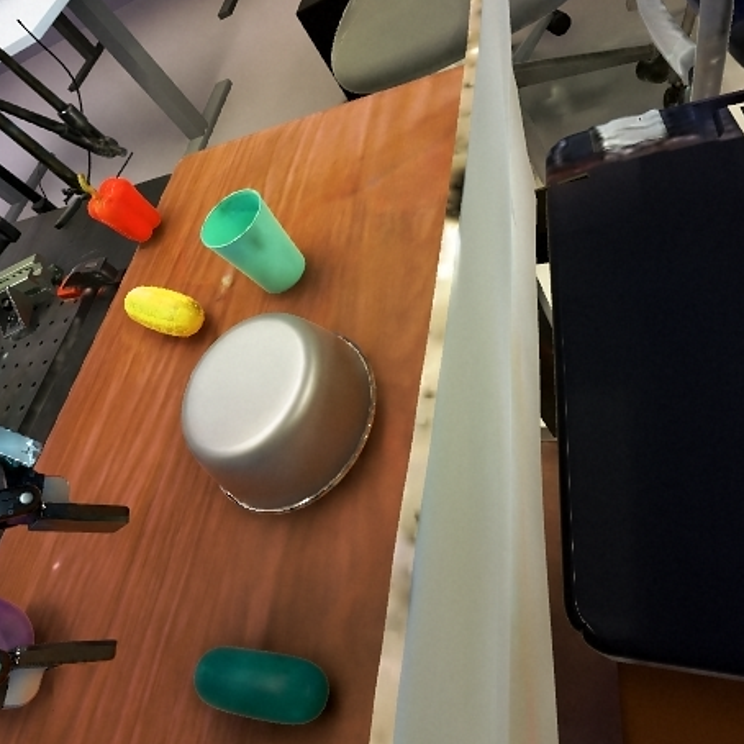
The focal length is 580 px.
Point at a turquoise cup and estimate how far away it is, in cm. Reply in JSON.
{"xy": [269, 251], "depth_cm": 39.2}
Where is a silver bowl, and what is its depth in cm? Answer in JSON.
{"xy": [308, 400], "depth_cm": 29.8}
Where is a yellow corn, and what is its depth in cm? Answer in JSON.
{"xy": [179, 318], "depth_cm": 42.4}
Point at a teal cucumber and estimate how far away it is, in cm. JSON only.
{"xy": [240, 692], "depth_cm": 25.6}
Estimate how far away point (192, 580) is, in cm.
32.6
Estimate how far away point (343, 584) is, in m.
0.283
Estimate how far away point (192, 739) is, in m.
0.277
